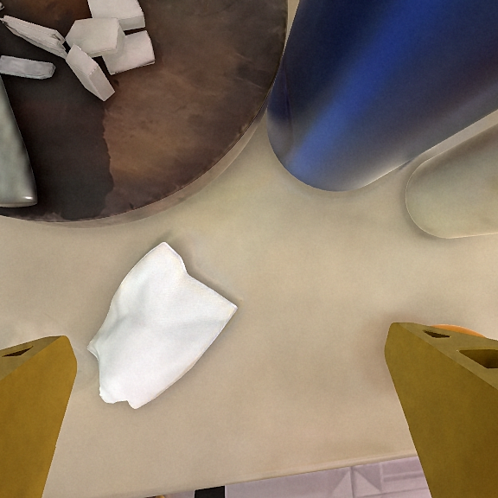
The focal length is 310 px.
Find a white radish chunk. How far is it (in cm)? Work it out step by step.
Location: (143, 52)
Opposite edges: (103, 59), (151, 46)
Size in the image = √((151 - 103)² + (59 - 46)²) = 50 px
Real size ≈ 3.4 cm
Depth = focal length · real size / size in the image = 310 · 3.4 / 50 = 21.1 cm
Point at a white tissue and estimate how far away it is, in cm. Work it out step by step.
Location: (178, 317)
Opposite edges: (111, 300), (188, 370)
Size in the image = √((188 - 111)² + (370 - 300)²) = 104 px
Real size ≈ 7.8 cm
Depth = focal length · real size / size in the image = 310 · 7.8 / 104 = 23.2 cm
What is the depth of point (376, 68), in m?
0.118
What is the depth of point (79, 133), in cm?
20.8
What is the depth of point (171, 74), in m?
0.214
